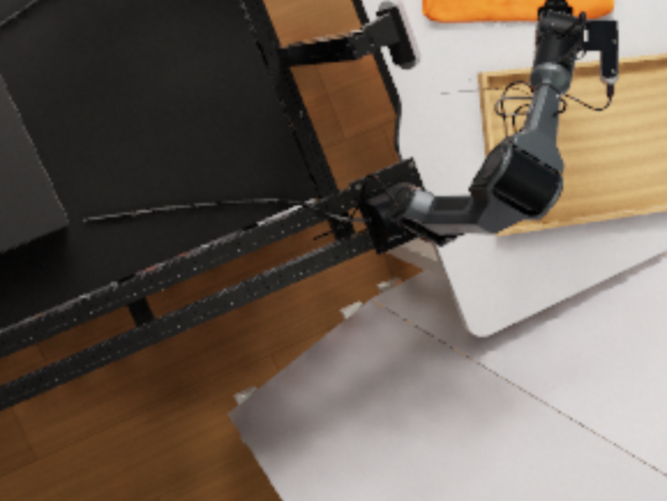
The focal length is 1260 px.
which farther the surface at (213, 93) vs the surface at (363, 315)	the surface at (363, 315)
camera range to the surface at (241, 190)	1.99 meters
the surface at (54, 28) distance from viewpoint	1.90 meters
shallower of the surface at (379, 352) and the surface at (647, 26)	the surface at (647, 26)
the surface at (638, 61) camera distance	2.12 meters
